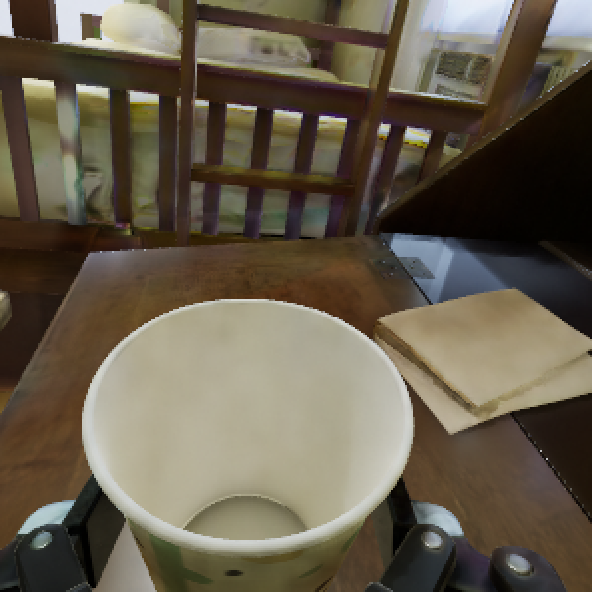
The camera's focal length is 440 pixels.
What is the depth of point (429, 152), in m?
1.02
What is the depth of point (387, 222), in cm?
52.0
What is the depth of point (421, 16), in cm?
155.8
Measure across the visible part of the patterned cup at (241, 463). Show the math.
Actual size: about 7.9 cm
Edge pixels: (95, 374), (356, 534)
Size in the image = sqrt((356 - 95)^2 + (534 - 374)^2) = 306 px
